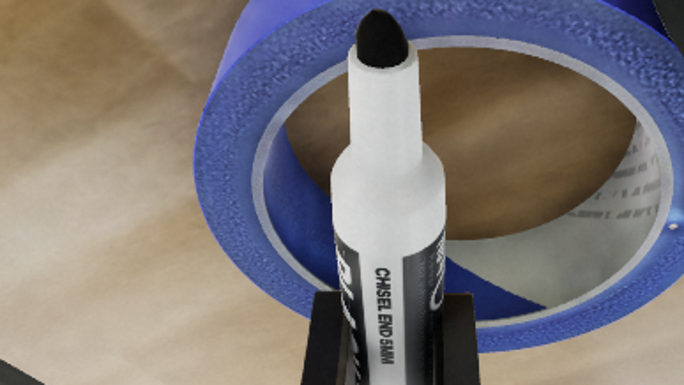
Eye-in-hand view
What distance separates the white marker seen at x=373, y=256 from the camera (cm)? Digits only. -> 11.0
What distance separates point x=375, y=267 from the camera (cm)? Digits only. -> 11.2
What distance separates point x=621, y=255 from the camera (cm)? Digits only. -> 15.8
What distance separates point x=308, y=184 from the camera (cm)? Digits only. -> 18.0
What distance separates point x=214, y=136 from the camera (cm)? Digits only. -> 14.1
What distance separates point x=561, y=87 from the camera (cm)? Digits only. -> 15.6
